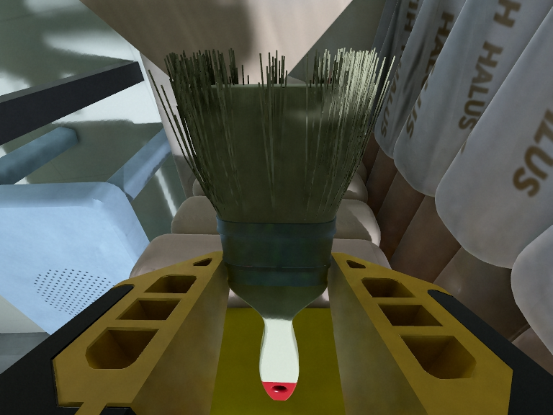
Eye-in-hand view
The depth of the paint brush at (276, 195) is 6.7 centimetres.
Point (66, 280) appears at a camera distance of 51.3 centimetres.
Measured from the camera, point (151, 363) is 4.4 centimetres away.
The distance separating the paint brush at (276, 195) and point (317, 99) is roughly 2.6 centimetres.
The distance from the camera to point (317, 99) is 5.4 centimetres.
